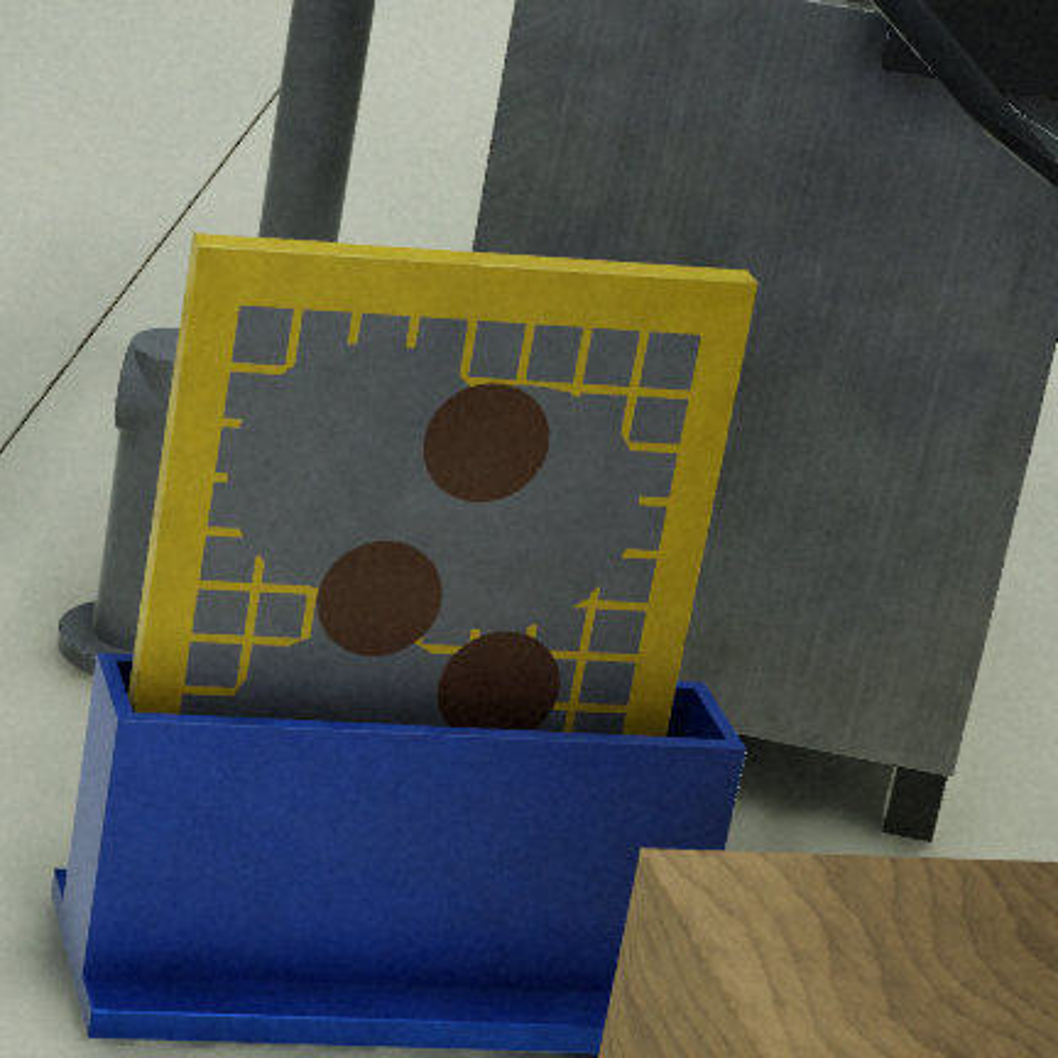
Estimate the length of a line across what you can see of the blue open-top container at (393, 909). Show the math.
Actual size: about 5.8 cm
Edges: (387, 1047), (403, 725)
Apparent size = sqrt((403 - 387)^2 + (1047 - 725)^2) = 322 px
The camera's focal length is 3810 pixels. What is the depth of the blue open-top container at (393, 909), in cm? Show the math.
Distance = focal length * actual size / apparent size = 3810 * 5.8 / 322 = 68.6 cm
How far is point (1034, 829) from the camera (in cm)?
77.8
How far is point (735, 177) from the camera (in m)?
0.721
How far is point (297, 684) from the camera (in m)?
0.659
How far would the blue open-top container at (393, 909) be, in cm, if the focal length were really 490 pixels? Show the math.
Distance = focal length * actual size / apparent size = 490 * 5.8 / 322 = 8.8 cm
